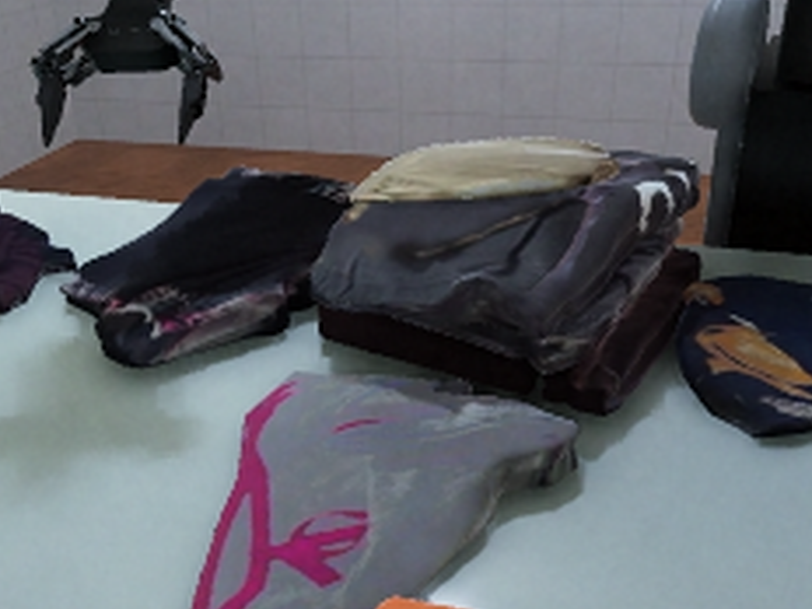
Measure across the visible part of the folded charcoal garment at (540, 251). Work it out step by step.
True size ≈ 30.1 cm
Edges: (311, 297), (668, 227)
Size in the image = √((668 − 311)² + (297 − 227)²) = 364 px
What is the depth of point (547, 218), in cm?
71.2
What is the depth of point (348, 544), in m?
0.540
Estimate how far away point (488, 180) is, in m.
0.752
